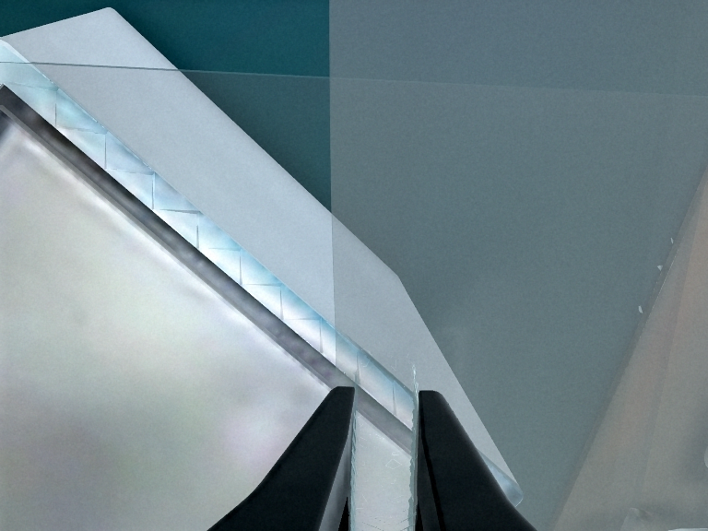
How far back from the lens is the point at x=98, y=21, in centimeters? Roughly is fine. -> 20 cm from the camera.
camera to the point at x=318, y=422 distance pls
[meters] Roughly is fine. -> It's roughly 0.10 m from the lens.
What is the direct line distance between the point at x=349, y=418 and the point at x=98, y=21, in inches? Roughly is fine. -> Roughly 6 in.
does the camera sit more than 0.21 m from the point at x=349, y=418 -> No
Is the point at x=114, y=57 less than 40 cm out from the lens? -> Yes
